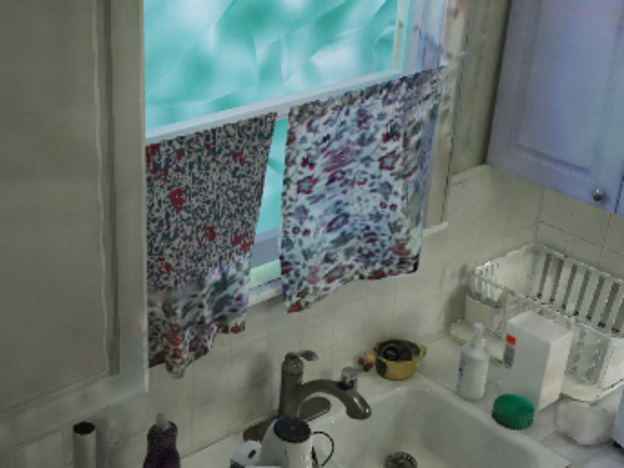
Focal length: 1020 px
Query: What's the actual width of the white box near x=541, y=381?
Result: I'd estimate 0.15 m.
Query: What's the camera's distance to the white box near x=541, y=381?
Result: Roughly 2.50 m from the viewpoint.
